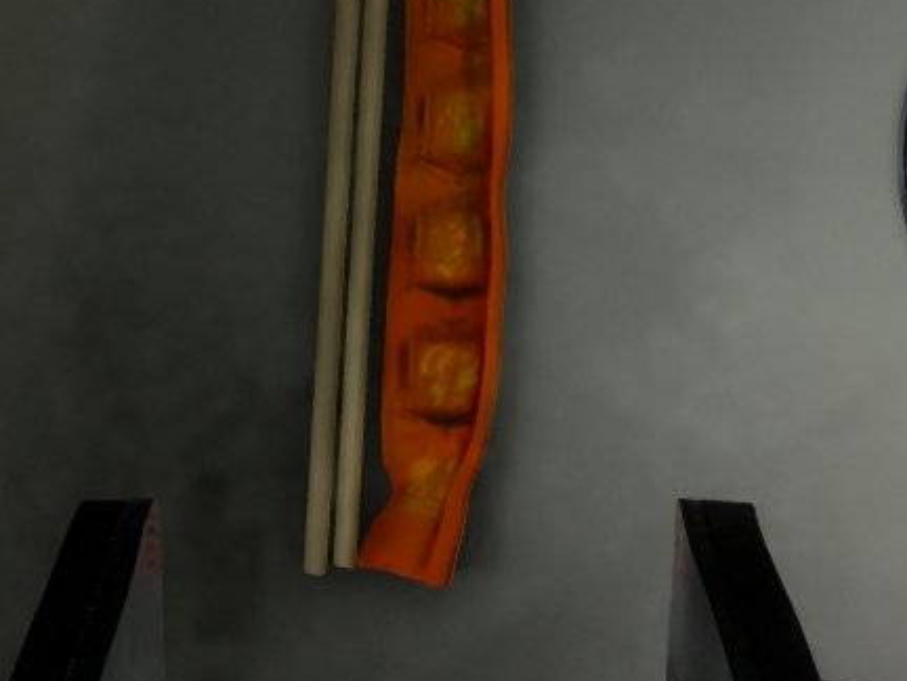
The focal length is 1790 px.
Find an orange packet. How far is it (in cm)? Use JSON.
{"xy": [460, 354], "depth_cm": 38.4}
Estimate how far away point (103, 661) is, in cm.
13.9
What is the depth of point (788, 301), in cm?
39.4
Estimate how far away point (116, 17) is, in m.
0.396
